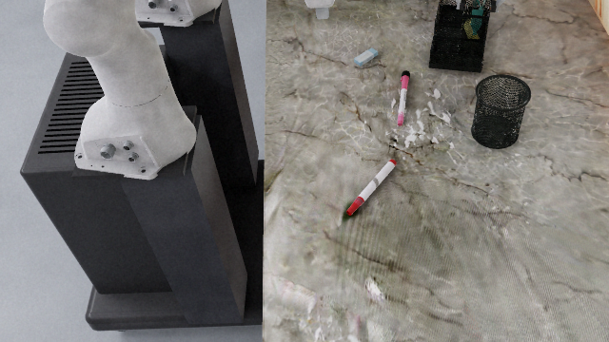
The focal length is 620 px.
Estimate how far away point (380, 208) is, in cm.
101.1
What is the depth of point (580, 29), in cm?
126.4
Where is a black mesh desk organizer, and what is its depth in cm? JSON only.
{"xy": [448, 47], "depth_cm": 125.8}
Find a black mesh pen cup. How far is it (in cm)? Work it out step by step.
Pixel: (493, 135)
Opposite edges: (489, 147), (507, 75)
Apparent span = sqrt((507 - 489)^2 + (147 - 75)^2) = 74 px
True span: about 12.8 cm
Depth = focal length * true span / apparent span = 620 * 12.8 / 74 = 107.2 cm
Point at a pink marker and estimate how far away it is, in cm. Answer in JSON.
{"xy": [402, 101], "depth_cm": 115.3}
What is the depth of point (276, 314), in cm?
90.1
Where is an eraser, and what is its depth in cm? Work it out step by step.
Pixel: (362, 61)
Opposite edges: (355, 63), (376, 50)
Apparent span = sqrt((376 - 355)^2 + (63 - 50)^2) = 25 px
True span: about 5.3 cm
Depth = focal length * true span / apparent span = 620 * 5.3 / 25 = 131.4 cm
